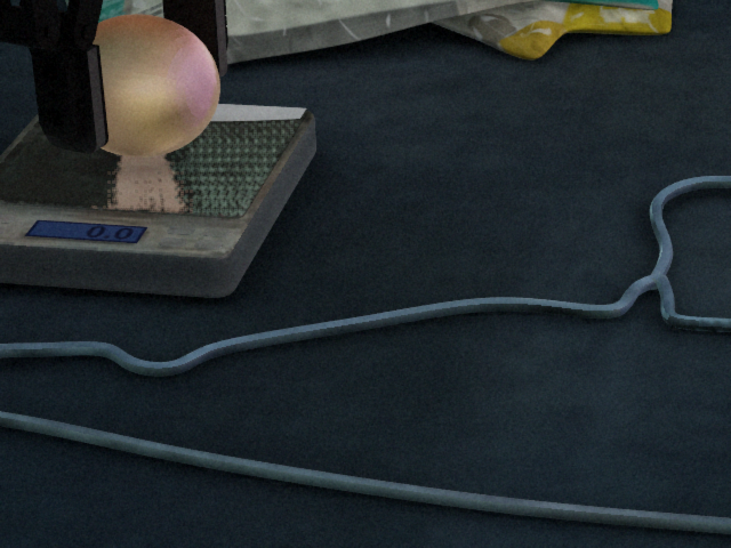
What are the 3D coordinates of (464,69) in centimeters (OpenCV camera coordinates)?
(4.0, -8.2, 92.5)

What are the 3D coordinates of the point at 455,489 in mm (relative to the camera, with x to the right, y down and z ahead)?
(25, 60, 639)

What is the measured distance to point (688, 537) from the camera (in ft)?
2.006

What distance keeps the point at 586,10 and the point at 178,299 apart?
276 millimetres

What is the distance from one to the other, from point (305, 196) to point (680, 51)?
0.196 metres

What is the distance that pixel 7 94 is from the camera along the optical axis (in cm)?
92.3

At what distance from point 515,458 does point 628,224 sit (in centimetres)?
15.9

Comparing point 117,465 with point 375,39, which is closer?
point 117,465

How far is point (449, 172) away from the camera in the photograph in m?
0.833

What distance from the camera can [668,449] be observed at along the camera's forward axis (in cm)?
65.3

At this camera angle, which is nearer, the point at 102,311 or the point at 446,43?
the point at 102,311

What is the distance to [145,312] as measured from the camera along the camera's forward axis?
74.4 cm

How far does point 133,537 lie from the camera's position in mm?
624

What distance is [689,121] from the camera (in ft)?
2.841

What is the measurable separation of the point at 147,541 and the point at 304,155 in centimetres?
24.2

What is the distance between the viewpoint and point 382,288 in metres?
0.752

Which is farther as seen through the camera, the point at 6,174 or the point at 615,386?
the point at 6,174
